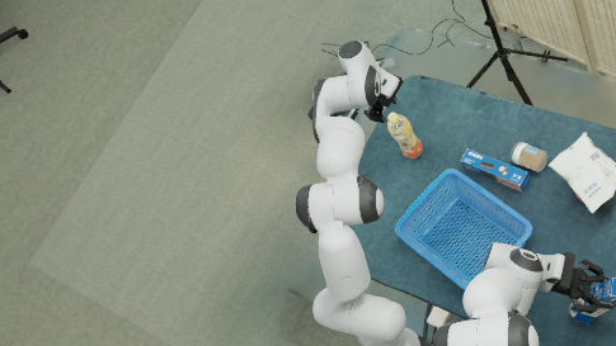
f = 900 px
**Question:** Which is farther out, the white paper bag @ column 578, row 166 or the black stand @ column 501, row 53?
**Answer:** black stand

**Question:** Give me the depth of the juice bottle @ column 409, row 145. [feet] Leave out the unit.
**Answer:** 9.3

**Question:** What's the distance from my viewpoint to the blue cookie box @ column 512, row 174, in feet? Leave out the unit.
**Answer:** 8.7

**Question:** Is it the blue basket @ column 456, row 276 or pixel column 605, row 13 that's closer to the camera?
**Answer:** blue basket @ column 456, row 276

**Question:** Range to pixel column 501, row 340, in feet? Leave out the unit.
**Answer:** 5.8

